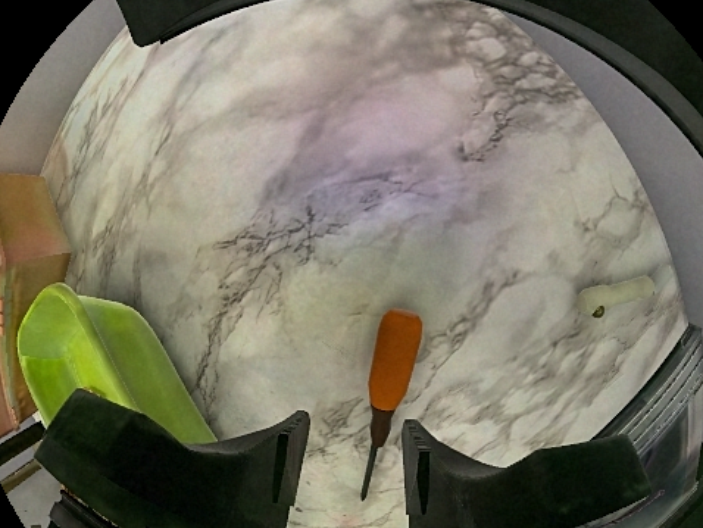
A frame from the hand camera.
To reach the spot at pixel [468, 315], the hand has to go right.
The side-to-side move that centers the gripper on the spot at pixel [269, 305] is 7 cm to the left.
From the fingertips, the distance to the spot at pixel [505, 446] comes to 16 cm.
Projected onto the approach axis, the distance from the fingertips to the spot at pixel [269, 305] comes to 7 cm.
To be level with the spot at pixel [468, 315], the gripper must still advance 7 cm.
